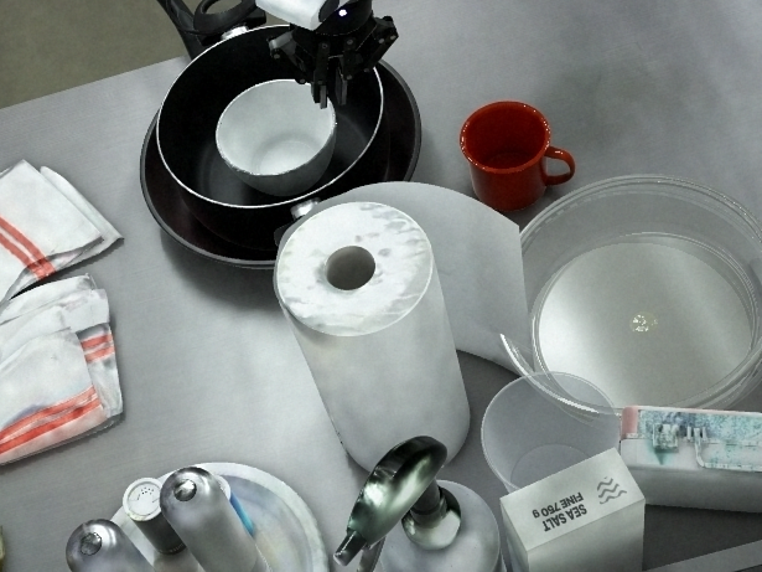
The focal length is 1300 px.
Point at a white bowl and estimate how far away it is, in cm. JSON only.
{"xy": [295, 142], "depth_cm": 146.1}
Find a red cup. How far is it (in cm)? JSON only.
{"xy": [498, 143], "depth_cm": 139.7}
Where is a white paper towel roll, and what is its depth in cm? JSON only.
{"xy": [399, 251], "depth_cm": 103.5}
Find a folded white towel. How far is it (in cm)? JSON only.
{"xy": [70, 376], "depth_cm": 133.9}
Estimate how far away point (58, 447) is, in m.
1.320
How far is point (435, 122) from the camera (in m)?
1.456
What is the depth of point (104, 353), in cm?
136.2
